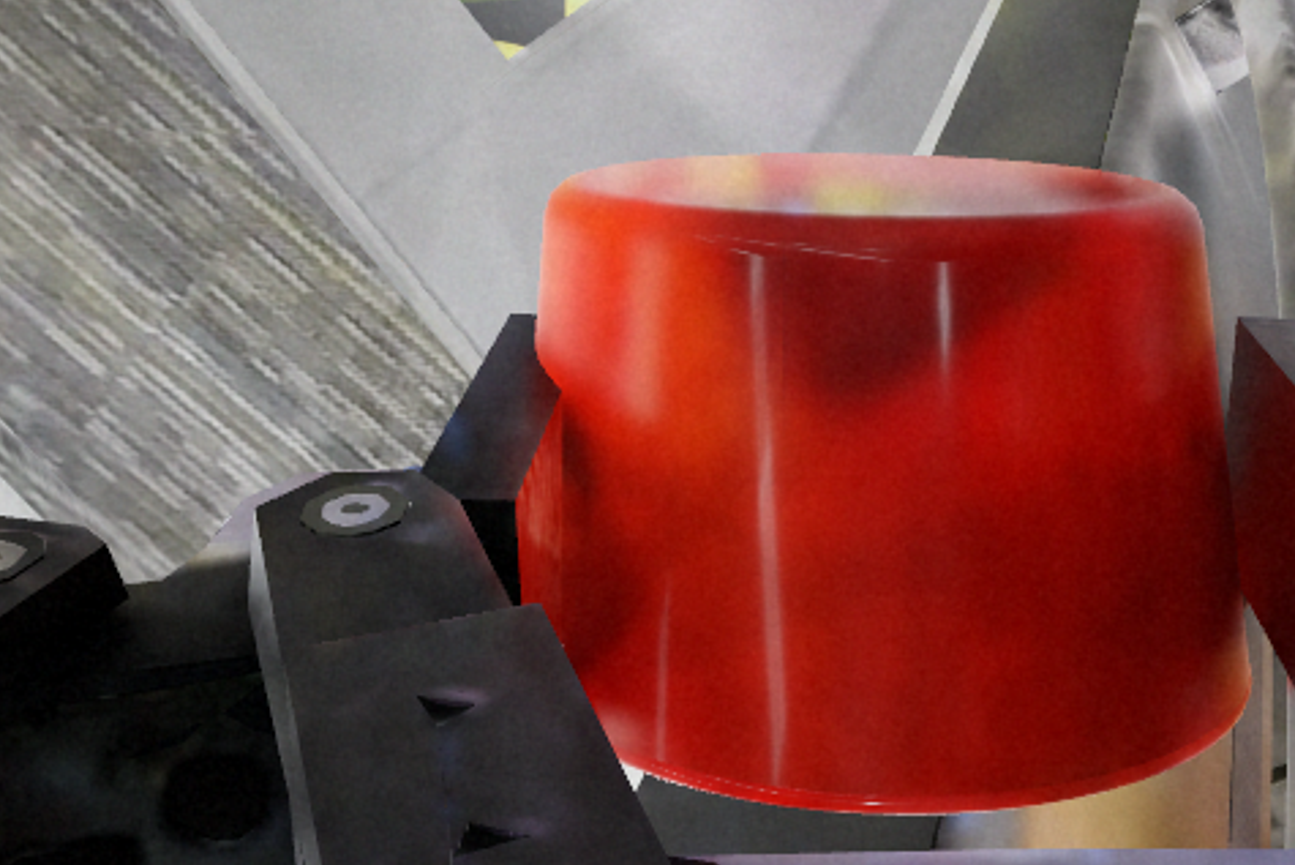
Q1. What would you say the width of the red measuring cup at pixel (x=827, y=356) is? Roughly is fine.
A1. About 5 cm

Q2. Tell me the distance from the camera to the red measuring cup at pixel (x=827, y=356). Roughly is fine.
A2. About 11 cm

